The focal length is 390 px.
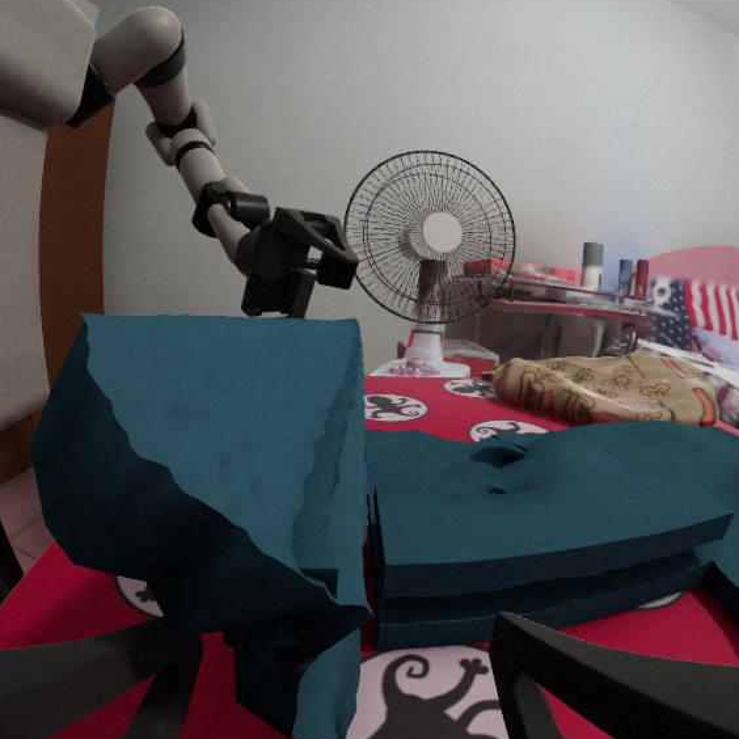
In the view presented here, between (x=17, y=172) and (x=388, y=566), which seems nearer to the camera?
(x=388, y=566)

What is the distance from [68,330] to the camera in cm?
144.7

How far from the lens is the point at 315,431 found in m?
0.083

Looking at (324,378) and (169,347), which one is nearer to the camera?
(169,347)

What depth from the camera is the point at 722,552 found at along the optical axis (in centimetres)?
17.3

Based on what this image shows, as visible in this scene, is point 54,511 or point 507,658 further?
point 507,658

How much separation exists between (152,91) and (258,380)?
56.2 cm

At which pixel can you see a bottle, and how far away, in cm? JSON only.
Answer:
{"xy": [594, 248], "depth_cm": 133.4}

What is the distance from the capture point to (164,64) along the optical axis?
32.2cm

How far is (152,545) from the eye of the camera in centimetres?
4.0

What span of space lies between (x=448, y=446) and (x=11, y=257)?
17.46 inches

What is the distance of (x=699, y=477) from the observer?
276mm

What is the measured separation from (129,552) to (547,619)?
0.209 m

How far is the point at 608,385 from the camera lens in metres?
0.580

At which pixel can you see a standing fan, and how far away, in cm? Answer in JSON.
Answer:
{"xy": [450, 229], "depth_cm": 81.0}

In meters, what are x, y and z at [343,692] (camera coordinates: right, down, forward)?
(-0.007, 0.104, 0.095)

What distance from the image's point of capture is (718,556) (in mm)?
171

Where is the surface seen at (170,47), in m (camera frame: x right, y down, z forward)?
(-0.222, -0.375, 0.301)

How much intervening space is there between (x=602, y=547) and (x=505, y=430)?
31.8cm

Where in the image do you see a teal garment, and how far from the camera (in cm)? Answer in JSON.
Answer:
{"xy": [237, 476], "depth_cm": 4.9}
